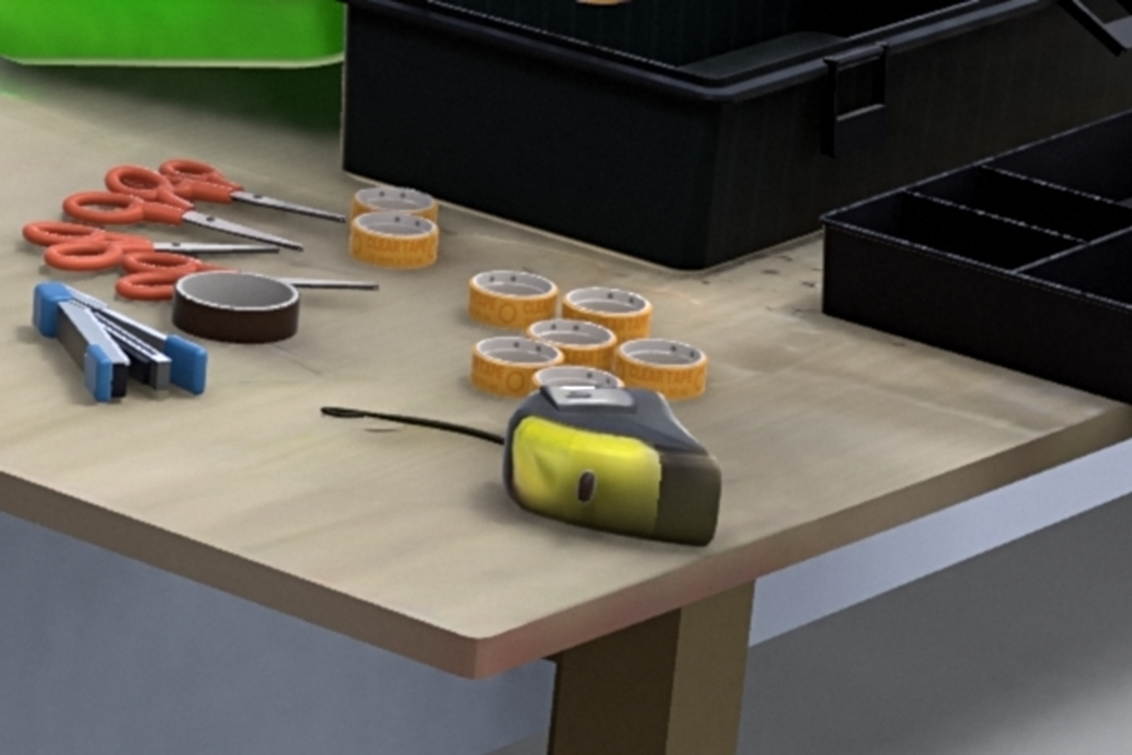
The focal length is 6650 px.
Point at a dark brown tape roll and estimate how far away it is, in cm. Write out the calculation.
Position in the image: (251, 308)
Edge pixels: (173, 302), (299, 313)
Size in the image = √((299 − 173)² + (313 − 302)²) = 126 px
Real size ≈ 4.8 cm
Depth = focal length × real size ÷ size in the image = 6650 × 4.8 ÷ 126 = 253.3 cm
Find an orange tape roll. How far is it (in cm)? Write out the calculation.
Position in the image: (372, 231)
Edge pixels: (350, 240), (438, 240)
Size in the image = 438 − 350 = 88 px
Real size ≈ 3.5 cm
Depth = focal length × real size ÷ size in the image = 6650 × 3.5 ÷ 88 = 264.5 cm
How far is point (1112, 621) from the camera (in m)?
4.23
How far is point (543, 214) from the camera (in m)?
2.67
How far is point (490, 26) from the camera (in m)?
2.66
